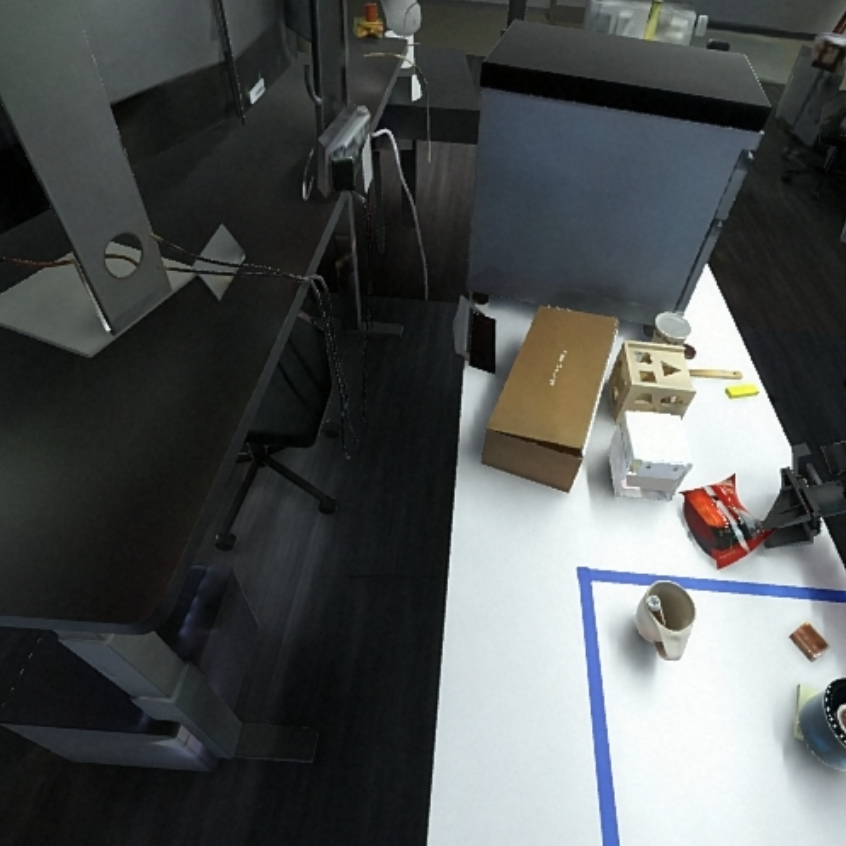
Between the black rectangular panel at (472, 325) and the cardboard box at (554, 440), which is nearer the lens?
(A) the cardboard box
(B) the black rectangular panel
(A) the cardboard box
For my lab report, what is the width of the cardboard box at (554, 440)?
(A) 7.8 inches
(B) 2.3 inches
(C) 1.3 inches
(D) 4.3 inches
(A) 7.8 inches
